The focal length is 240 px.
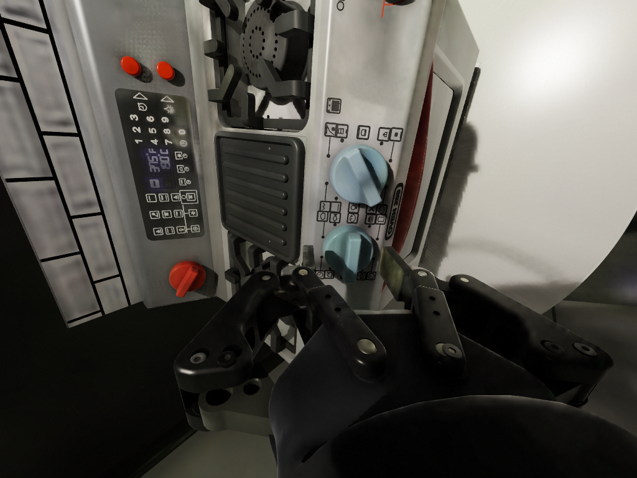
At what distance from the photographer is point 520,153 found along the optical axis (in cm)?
36.7

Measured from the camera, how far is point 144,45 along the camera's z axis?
8.59 inches

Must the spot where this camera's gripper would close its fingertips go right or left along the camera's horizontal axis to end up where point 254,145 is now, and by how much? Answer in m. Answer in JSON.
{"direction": "left", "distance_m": 0.077}

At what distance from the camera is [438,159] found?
367 millimetres

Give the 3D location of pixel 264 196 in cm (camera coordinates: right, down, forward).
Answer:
(-4.9, -3.9, 21.3)

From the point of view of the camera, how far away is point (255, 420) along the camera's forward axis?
6.7 centimetres

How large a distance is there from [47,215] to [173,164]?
0.405ft

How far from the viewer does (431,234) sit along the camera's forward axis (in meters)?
0.485

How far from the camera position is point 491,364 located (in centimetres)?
7.5

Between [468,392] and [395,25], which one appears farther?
[395,25]

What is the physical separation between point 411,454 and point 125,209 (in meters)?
0.330

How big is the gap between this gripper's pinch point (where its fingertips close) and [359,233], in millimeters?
22

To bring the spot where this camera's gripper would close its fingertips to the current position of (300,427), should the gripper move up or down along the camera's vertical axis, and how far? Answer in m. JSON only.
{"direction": "down", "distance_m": 0.032}

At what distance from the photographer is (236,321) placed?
85 millimetres

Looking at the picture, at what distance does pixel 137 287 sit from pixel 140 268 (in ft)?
0.123

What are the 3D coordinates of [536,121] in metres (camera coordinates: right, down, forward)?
(0.322, -0.174, 0.347)

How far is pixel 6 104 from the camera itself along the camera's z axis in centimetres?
19.3

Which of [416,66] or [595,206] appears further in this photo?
[595,206]

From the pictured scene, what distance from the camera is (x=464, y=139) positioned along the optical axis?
40.9cm

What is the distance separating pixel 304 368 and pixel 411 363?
34mm

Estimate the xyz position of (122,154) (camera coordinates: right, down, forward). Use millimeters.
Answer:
(-202, -87, 242)

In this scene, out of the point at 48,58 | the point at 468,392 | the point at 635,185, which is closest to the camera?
the point at 468,392

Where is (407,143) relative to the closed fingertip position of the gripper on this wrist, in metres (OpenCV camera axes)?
(0.045, -0.084, 0.003)

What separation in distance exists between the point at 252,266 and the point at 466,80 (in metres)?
0.379

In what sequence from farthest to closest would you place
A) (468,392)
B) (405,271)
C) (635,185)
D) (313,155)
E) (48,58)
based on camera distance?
(635,185), (48,58), (313,155), (405,271), (468,392)

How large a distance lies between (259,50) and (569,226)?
47.2cm

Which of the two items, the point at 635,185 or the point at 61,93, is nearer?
the point at 61,93
